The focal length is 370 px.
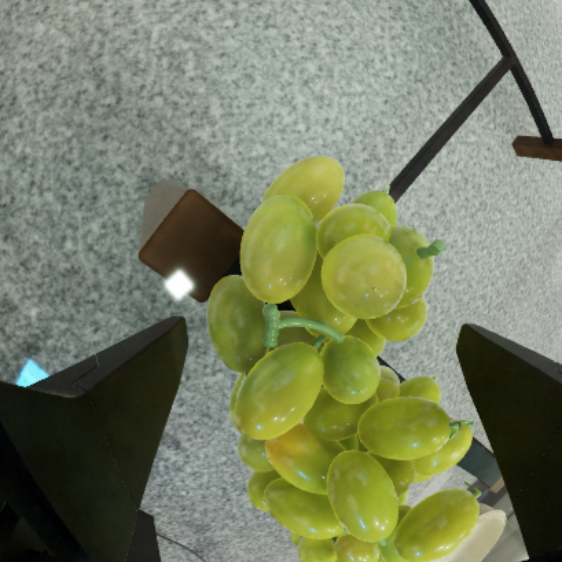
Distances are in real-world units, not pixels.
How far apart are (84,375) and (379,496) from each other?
0.273ft

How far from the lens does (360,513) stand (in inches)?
3.45

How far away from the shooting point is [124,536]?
6.4 cm

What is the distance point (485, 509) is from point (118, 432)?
33.1cm

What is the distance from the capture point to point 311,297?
107mm

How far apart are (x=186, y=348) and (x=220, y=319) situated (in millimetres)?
14

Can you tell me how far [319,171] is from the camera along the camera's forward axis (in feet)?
0.378

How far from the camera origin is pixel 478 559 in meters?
0.287

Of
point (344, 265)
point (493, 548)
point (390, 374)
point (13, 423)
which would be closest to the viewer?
point (13, 423)

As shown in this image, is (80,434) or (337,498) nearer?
(80,434)

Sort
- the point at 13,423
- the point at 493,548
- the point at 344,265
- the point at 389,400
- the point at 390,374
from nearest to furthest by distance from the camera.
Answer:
the point at 13,423 < the point at 344,265 < the point at 389,400 < the point at 390,374 < the point at 493,548

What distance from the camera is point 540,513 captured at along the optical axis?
5.8 cm

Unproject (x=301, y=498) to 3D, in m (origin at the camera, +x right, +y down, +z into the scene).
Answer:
(0.006, 0.074, 0.111)

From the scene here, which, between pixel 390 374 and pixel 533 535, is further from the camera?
pixel 390 374

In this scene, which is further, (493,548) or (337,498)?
(493,548)

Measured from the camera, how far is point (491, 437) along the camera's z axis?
3.28 inches

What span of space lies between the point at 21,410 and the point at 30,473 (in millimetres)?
10

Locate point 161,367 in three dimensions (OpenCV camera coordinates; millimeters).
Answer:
(-30, 21, 88)

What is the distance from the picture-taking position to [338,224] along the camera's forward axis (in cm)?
9.3

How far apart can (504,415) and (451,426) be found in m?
0.018

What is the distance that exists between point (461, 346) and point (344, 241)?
53 mm

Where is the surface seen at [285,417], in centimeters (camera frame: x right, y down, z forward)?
(0.1, 3.4, 8.9)

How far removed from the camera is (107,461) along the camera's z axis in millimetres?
62
